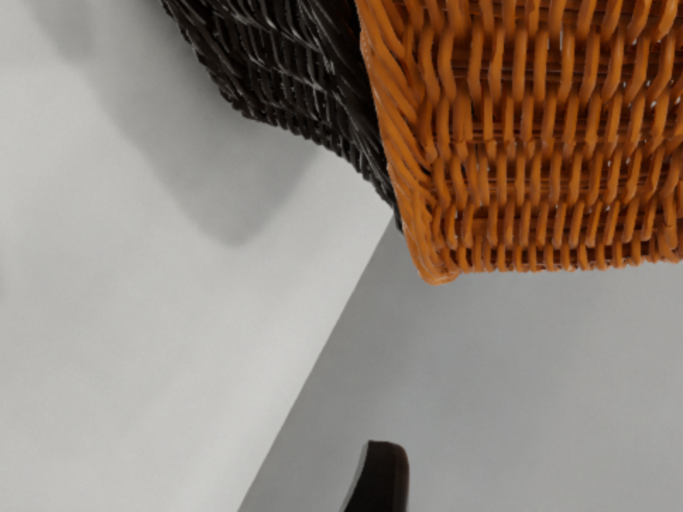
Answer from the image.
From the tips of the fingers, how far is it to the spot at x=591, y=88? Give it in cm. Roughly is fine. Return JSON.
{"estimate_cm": 9}
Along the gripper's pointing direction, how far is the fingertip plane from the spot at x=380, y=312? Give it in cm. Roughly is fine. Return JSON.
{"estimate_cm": 33}
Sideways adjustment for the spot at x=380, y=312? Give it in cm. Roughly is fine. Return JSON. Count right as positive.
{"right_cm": -3}
